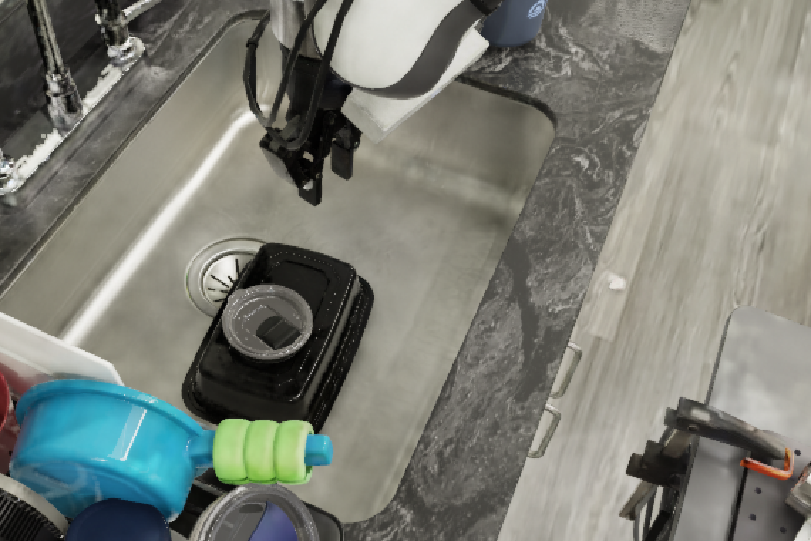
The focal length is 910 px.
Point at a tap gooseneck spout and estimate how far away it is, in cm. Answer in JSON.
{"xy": [47, 49], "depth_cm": 83.2}
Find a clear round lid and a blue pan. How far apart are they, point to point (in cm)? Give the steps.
Clear round lid: pixel (279, 336), depth ≈ 88.9 cm
Blue pan: pixel (76, 444), depth ≈ 48.9 cm
Gap in the image plane ≈ 7.0 cm
Depth gap = 88.9 − 48.9 = 40.0 cm
Straight-line distance = √(gap in the image plane² + depth gap²) = √(7.0² + 40.0²) = 40.6 cm
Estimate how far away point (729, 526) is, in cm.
75.3
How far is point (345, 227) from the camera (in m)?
1.060
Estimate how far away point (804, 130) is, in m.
2.285
